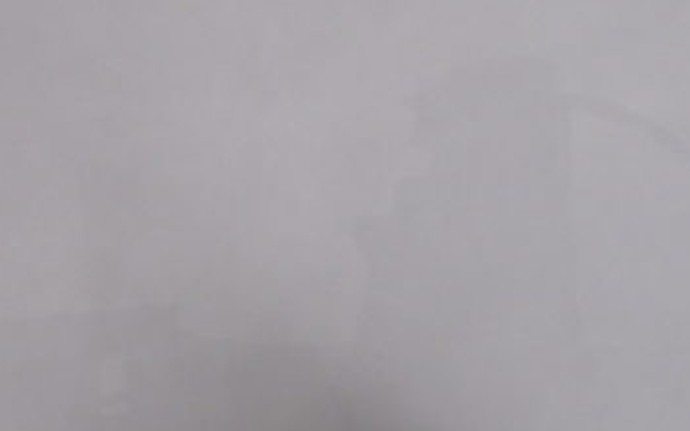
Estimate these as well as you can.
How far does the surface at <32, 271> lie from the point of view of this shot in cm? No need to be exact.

About 17 cm

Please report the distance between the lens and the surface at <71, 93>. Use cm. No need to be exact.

About 17 cm

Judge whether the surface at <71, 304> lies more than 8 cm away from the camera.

Yes

